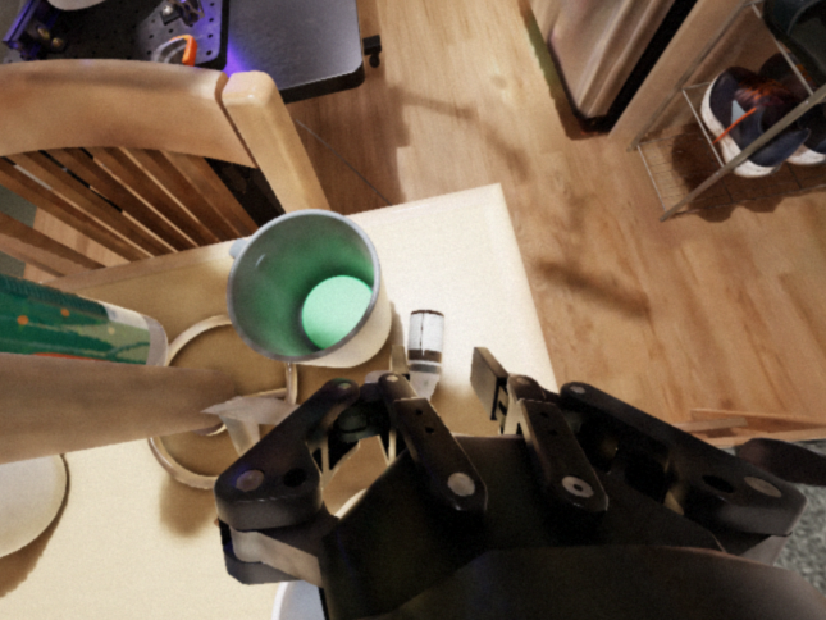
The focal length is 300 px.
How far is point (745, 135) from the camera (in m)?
0.736
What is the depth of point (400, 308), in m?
0.246
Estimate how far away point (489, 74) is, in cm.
124.0
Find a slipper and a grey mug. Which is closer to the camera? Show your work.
Slipper: pixel (792, 12), depth ≈ 60.8 cm
Grey mug: pixel (267, 326), depth ≈ 19.5 cm
Comparison: 19.5 < 60.8
Closer to the camera: grey mug
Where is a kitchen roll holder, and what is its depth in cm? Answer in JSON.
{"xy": [185, 475], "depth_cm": 23.1}
